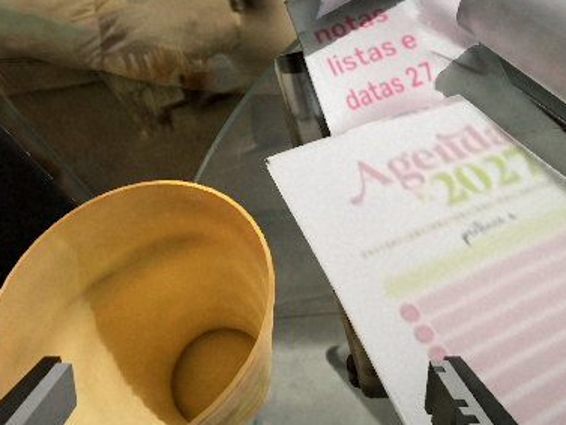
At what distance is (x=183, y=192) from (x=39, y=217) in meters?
0.200

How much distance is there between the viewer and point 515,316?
0.165m

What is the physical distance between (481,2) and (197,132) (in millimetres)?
627

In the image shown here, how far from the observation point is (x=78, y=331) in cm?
16.6

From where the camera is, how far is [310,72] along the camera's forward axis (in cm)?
25.8

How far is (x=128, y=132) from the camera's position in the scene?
0.762 meters

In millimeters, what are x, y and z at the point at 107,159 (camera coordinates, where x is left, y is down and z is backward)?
(362, -109, -828)

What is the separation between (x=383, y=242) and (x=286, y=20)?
20.44 inches

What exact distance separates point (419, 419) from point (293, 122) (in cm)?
17.2

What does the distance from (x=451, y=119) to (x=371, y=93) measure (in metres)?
0.050

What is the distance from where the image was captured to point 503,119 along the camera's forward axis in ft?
0.742

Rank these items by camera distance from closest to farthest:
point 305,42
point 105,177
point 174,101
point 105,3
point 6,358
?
point 6,358, point 305,42, point 105,3, point 174,101, point 105,177

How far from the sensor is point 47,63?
23.94 inches

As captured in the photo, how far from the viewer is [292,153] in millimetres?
208

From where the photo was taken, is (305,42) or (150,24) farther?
(150,24)

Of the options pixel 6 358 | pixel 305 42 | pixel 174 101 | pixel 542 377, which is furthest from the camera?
pixel 174 101

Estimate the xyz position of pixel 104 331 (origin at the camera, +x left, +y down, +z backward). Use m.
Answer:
(0.081, 0.054, -0.182)

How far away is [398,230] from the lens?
0.186 meters

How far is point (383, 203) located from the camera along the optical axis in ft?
0.635

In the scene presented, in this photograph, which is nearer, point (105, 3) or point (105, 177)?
point (105, 3)

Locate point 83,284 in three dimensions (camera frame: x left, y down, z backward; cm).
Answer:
(8.2, 3.0, -16.6)

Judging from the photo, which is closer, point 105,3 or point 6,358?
point 6,358

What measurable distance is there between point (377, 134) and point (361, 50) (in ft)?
0.274
